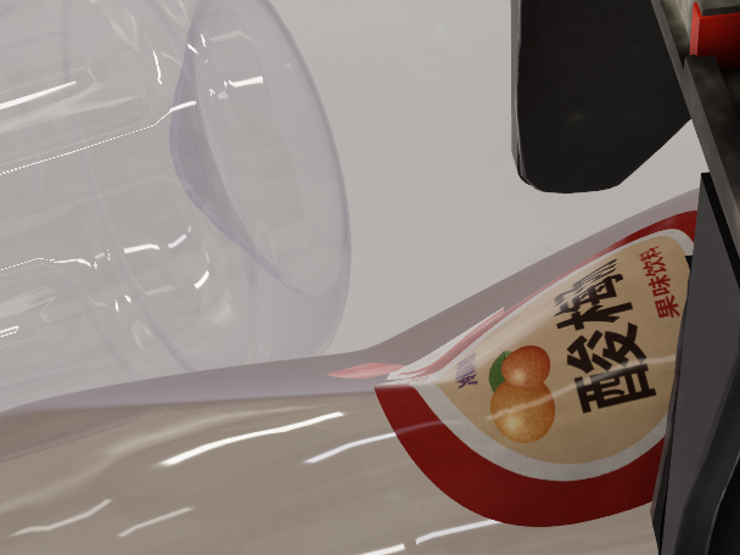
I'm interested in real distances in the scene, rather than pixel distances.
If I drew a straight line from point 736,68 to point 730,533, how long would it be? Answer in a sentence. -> A straight line from point 736,68 to point 730,533 would be 2.4 inches long.
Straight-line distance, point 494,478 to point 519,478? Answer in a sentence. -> The Euclidean distance from point 494,478 to point 519,478 measures 0.1 inches.
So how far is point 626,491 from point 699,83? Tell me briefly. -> Straight-line distance, point 626,491 to point 699,83: 3.0 inches.
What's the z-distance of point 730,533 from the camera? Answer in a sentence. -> Point 730,533 sits 20.3 inches from the camera.
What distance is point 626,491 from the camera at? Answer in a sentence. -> The camera's distance to point 626,491 comes out to 21.1 inches.
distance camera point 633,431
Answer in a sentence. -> In camera coordinates, point 633,431 has a depth of 21.1 inches.
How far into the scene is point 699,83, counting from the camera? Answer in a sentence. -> The range from the camera to point 699,83 is 18.7 inches.
